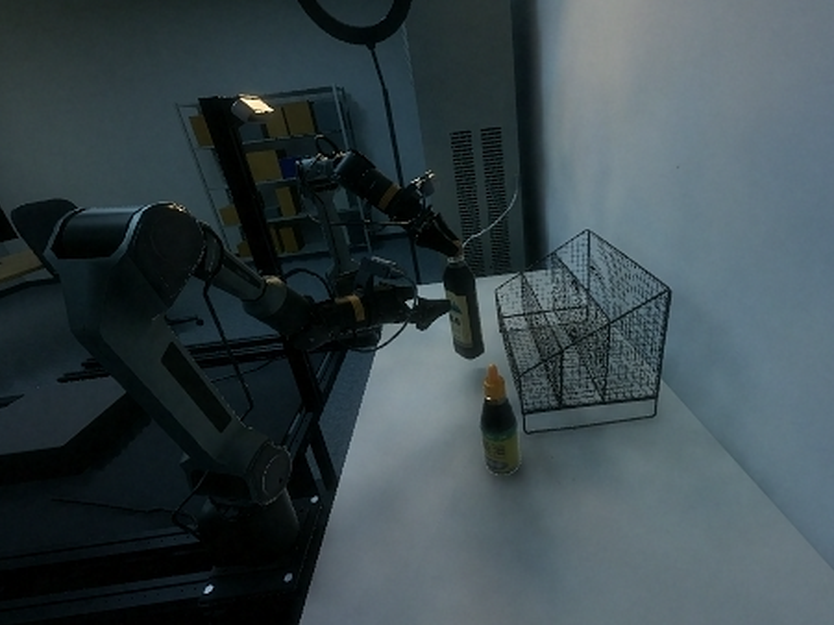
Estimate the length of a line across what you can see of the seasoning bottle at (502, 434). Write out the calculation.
True size ≈ 5.3 cm
Edge pixels: (480, 437), (517, 433)
Size in pixels = sqrt((517 - 480)^2 + (437 - 433)^2) = 37 px
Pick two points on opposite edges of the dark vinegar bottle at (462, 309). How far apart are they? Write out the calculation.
True size ≈ 21.7 cm
Edge pixels: (455, 257), (470, 360)
Size in pixels = sqrt((470 - 455)^2 + (360 - 257)^2) = 104 px
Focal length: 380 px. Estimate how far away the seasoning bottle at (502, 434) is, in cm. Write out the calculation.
Distance from the camera = focal length * true size / size in pixels = 380 * 5.3 / 37 = 54.4 cm
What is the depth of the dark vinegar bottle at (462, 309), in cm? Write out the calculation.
Distance from the camera = focal length * true size / size in pixels = 380 * 21.7 / 104 = 79.3 cm
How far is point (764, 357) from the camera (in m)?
0.475
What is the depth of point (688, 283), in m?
0.611
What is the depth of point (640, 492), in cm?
52.6
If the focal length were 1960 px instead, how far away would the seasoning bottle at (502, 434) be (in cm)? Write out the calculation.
Distance from the camera = focal length * true size / size in pixels = 1960 * 5.3 / 37 = 280.8 cm
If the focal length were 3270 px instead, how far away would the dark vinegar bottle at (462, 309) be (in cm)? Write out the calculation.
Distance from the camera = focal length * true size / size in pixels = 3270 * 21.7 / 104 = 682.3 cm
